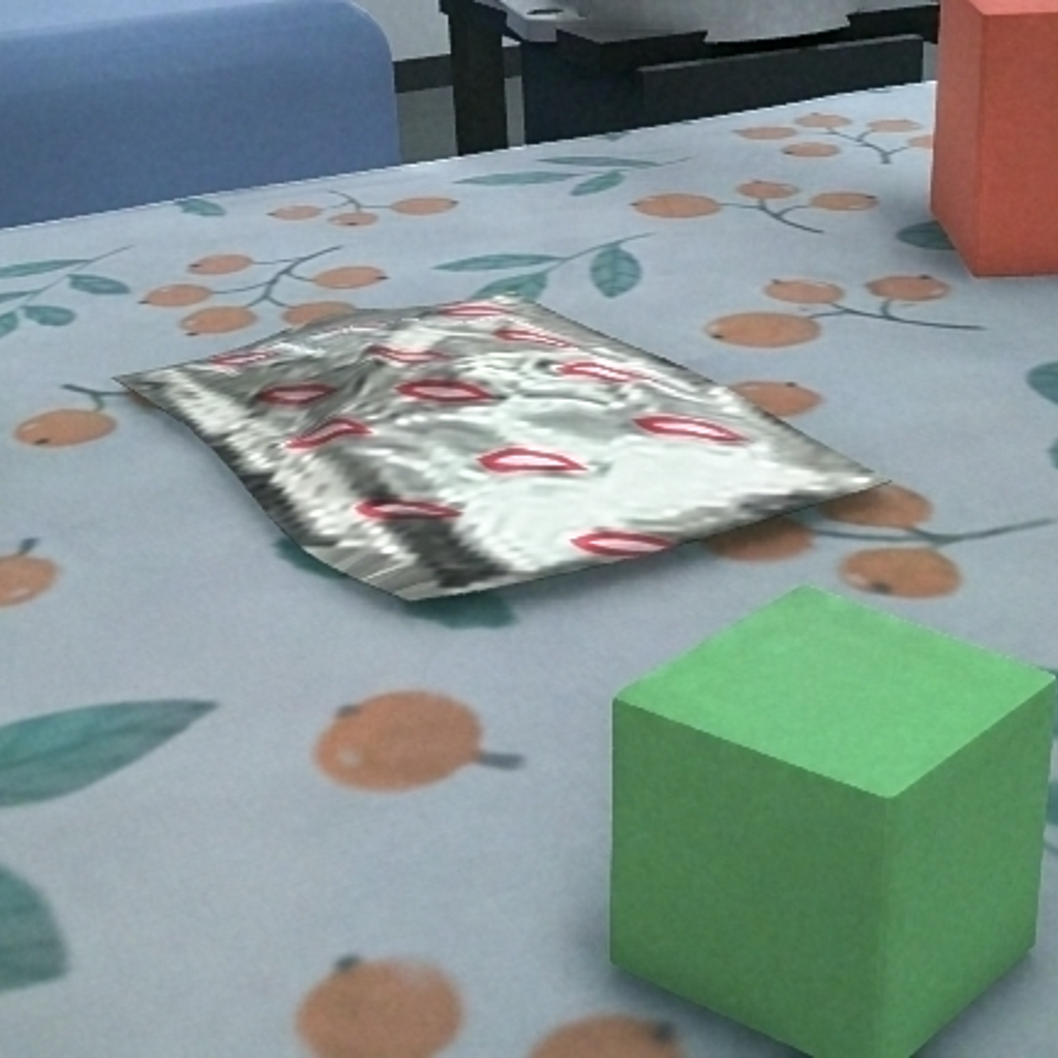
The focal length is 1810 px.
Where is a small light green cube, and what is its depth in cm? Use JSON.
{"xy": [824, 868], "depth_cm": 19.3}
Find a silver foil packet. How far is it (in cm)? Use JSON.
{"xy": [334, 422], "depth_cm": 37.0}
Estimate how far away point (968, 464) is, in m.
0.361
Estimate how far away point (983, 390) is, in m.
0.398
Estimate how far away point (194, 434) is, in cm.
39.3
